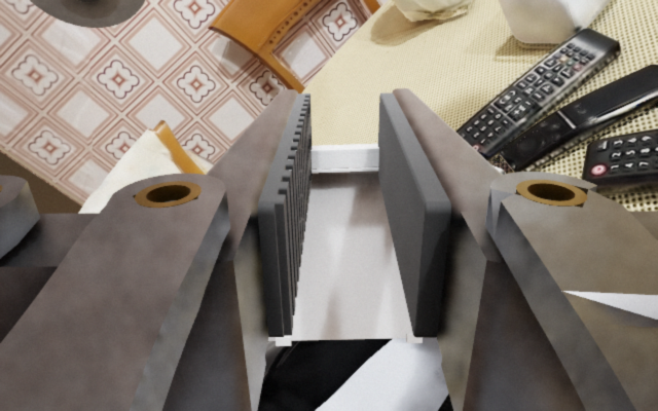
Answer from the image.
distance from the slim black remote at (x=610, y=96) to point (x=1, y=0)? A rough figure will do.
approx. 5 ft
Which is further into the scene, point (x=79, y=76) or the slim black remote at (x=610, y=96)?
point (x=79, y=76)
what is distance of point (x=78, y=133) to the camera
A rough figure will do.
approx. 4 ft
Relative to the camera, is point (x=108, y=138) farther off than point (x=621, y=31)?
yes
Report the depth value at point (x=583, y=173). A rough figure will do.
approx. 1 ft
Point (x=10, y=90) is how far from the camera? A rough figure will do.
approx. 4 ft
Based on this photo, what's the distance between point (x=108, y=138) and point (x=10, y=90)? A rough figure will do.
approx. 1 ft
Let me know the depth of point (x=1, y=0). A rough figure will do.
approx. 4 ft
